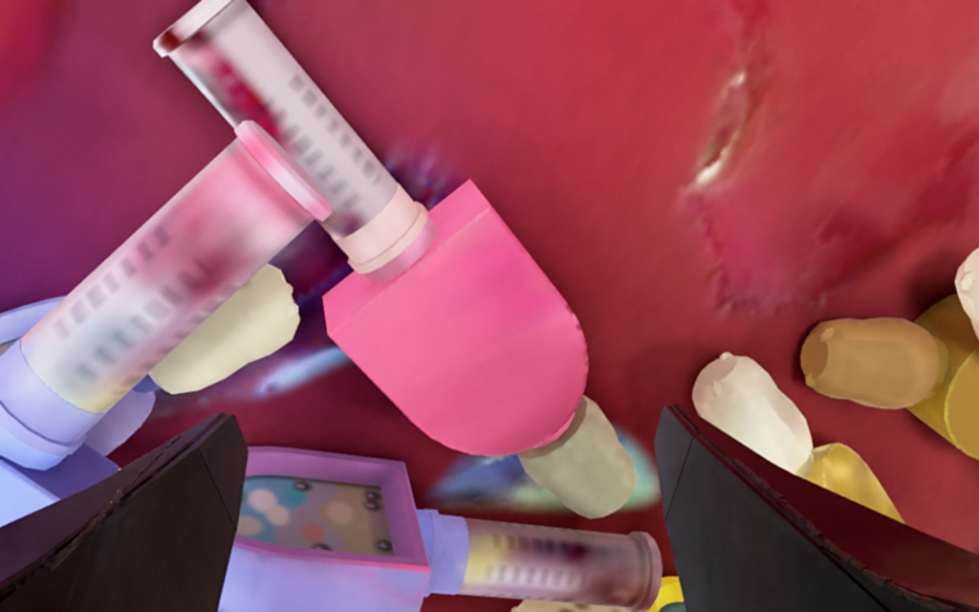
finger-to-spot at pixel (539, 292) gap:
3.3 inches.
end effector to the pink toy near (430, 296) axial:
2.4 inches.
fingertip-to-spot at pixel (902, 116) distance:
7.1 inches.
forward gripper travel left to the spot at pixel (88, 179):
3.2 inches.
